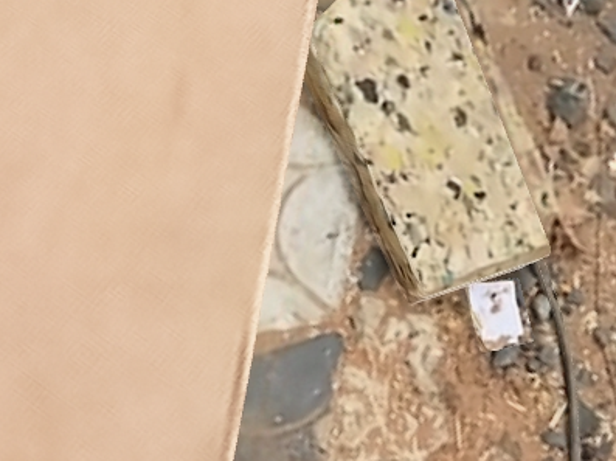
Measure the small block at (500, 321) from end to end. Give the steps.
Actual span ~ 5.3 cm
Endpoints: (491, 281), (507, 347)
Span in the image = sqrt((507 - 491)**2 + (347 - 281)**2) = 68 px
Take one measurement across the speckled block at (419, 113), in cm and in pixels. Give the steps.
Actual span ~ 13.2 cm
Endpoints: (335, 147), (488, 87)
Span in the image = sqrt((488 - 335)**2 + (147 - 87)**2) = 164 px
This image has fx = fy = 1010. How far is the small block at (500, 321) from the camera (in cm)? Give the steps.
Depth = focal length * actual span / span in the image = 1010 * 5.3 / 68 = 78.7 cm
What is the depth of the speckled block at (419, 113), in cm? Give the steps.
Depth = focal length * actual span / span in the image = 1010 * 13.2 / 164 = 81.3 cm
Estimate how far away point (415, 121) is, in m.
0.782
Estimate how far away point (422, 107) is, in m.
0.785
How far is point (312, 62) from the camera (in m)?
0.821
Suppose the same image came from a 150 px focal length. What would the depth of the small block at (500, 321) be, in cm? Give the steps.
Depth = focal length * actual span / span in the image = 150 * 5.3 / 68 = 11.7 cm
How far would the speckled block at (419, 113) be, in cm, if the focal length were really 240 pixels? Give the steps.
Depth = focal length * actual span / span in the image = 240 * 13.2 / 164 = 19.3 cm
